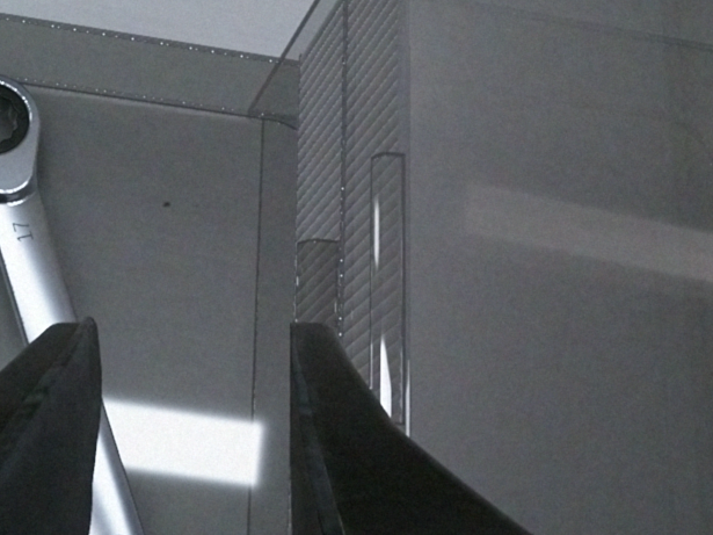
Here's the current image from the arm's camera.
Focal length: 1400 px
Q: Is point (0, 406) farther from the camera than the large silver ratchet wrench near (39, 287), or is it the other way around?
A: The large silver ratchet wrench near (39, 287).
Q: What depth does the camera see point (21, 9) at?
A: ~52.6 centimetres.
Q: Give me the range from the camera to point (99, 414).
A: ~14.8 centimetres.
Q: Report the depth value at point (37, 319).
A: ~47.2 centimetres.
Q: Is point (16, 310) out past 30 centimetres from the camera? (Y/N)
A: Y.
